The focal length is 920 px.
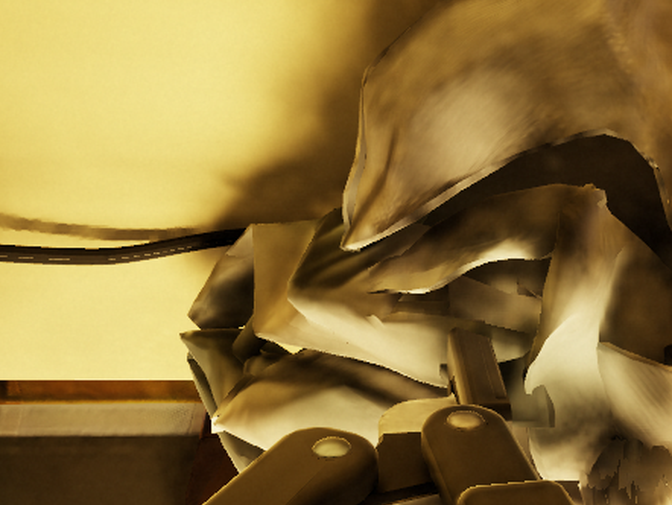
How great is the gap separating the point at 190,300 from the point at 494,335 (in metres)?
0.19

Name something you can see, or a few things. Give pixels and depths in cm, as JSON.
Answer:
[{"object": "lamp cord", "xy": [75, 254], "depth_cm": 28.1}]

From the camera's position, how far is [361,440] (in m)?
0.12

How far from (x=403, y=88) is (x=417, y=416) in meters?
0.06

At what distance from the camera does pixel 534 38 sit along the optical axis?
0.487ft

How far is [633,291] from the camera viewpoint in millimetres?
144

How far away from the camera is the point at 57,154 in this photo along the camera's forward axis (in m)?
0.26

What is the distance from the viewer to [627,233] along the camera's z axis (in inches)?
5.67

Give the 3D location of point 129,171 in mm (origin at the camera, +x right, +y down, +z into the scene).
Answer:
(-59, -23, 267)

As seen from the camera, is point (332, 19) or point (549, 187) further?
point (332, 19)

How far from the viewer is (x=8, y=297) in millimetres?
322

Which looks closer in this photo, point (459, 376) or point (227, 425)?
point (459, 376)

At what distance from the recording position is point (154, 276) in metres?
0.31

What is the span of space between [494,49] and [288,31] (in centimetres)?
8.5

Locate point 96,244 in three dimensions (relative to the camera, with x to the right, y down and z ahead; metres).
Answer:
(-0.076, -0.003, 0.296)

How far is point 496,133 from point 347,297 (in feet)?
0.17

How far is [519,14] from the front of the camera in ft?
0.50

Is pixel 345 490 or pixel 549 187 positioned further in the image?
pixel 549 187
